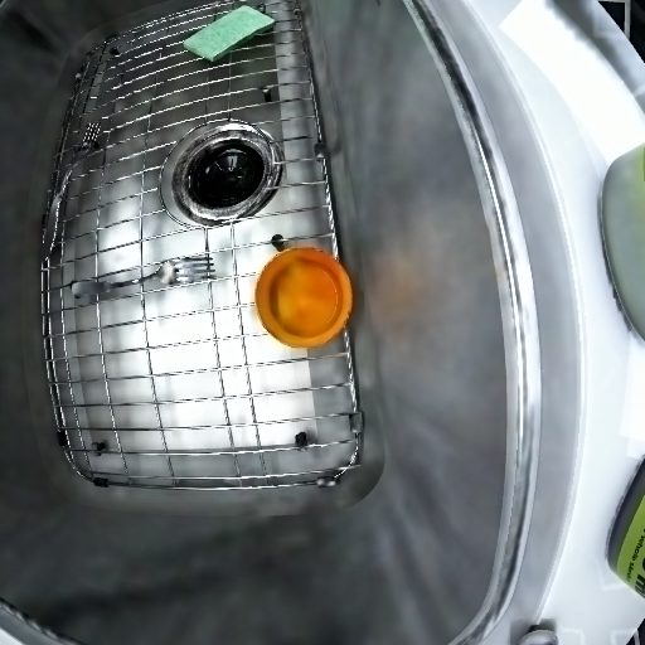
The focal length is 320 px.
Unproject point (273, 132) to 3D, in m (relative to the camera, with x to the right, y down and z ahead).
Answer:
(-0.054, -0.212, 0.308)

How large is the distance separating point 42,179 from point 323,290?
40.1 cm

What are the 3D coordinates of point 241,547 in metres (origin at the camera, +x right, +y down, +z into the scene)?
(-0.067, 0.185, 0.209)

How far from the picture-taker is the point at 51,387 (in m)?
0.27

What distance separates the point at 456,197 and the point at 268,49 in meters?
0.40

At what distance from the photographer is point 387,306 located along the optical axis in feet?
0.69

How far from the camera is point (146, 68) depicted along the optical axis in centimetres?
30.2

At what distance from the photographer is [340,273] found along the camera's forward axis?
0.25 metres

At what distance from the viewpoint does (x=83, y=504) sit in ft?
0.81

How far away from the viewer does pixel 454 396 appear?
4.88 inches

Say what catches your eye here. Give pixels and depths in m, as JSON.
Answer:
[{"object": "fork", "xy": [168, 275], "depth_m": 0.275}, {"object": "sink bottom grid", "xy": [357, 423], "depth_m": 0.273}, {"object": "green sponge", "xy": [222, 39], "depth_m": 0.269}, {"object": "small orange bowl", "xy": [318, 287], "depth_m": 0.274}]

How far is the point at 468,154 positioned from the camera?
8.8 cm

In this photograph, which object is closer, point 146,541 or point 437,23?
point 437,23

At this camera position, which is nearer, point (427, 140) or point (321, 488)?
point (427, 140)

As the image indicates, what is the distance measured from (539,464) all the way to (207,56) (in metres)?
0.47

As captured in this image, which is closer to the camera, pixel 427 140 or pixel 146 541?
pixel 427 140

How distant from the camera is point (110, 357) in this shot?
0.29 m

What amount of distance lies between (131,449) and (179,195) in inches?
11.33
